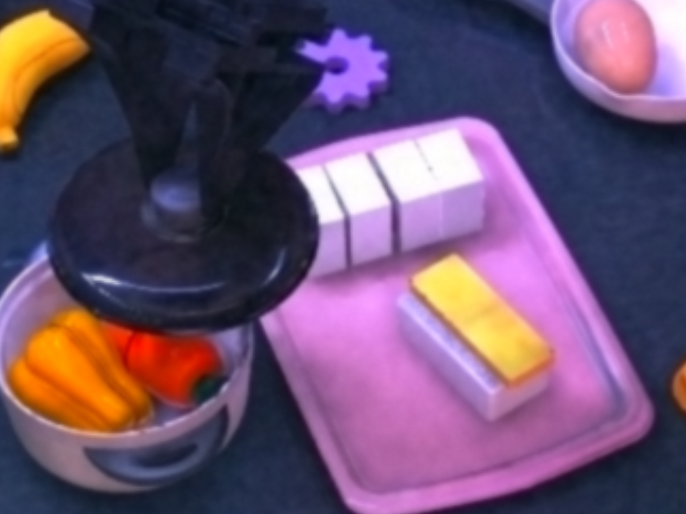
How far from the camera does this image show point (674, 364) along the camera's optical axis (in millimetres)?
1125

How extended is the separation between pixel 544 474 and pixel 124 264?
21.2 cm

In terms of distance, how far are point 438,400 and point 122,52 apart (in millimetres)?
248

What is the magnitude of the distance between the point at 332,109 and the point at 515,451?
232 mm

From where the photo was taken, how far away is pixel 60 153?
1.22 metres

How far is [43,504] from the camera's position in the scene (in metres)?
1.08

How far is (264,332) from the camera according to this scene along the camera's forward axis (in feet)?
3.75

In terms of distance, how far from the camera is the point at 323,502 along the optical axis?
42.43 inches

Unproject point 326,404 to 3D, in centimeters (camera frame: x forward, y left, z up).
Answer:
(111.1, 0.8, -6.7)

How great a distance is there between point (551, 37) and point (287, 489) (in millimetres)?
319

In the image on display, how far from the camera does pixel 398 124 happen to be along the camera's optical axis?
1233 mm

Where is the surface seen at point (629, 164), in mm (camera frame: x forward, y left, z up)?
(1211, -143, 46)

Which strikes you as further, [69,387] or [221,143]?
[69,387]

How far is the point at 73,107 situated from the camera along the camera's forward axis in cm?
124.6

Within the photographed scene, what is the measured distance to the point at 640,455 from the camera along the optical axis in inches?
42.94

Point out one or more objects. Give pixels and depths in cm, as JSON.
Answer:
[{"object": "brown toy egg", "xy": [621, 66], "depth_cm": 121.1}, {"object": "yellow slab", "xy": [478, 328], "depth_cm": 109.7}, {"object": "white sushi slice", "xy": [362, 179], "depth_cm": 115.4}, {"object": "white rectangular block", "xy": [464, 190], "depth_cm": 115.4}]
